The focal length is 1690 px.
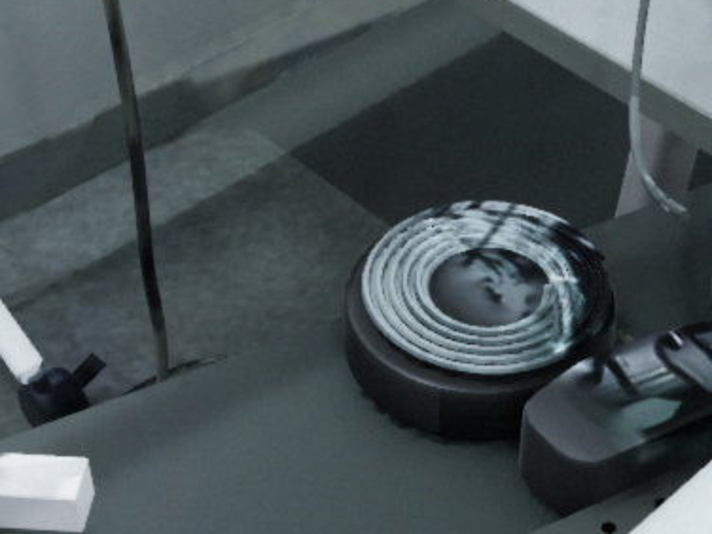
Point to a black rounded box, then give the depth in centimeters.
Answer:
[565,457], 65.5 centimeters

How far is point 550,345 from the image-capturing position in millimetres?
698

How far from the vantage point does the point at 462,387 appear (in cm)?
69.1

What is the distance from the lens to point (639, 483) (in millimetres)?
673

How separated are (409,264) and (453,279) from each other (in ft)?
0.067

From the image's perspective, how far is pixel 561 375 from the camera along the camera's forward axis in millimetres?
686

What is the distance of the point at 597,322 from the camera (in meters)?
0.708

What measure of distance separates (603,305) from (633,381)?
4.6cm

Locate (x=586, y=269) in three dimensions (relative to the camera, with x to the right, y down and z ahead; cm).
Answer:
(10.0, 0.1, 73.4)

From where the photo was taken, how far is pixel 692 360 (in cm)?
69.0

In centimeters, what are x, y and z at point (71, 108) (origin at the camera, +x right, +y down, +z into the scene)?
(-31.3, -17.4, 190.4)

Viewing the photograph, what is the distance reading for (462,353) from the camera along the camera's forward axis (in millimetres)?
704

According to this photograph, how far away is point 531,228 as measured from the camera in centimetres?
75.4

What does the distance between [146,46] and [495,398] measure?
1.312m

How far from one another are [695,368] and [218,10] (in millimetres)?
1370
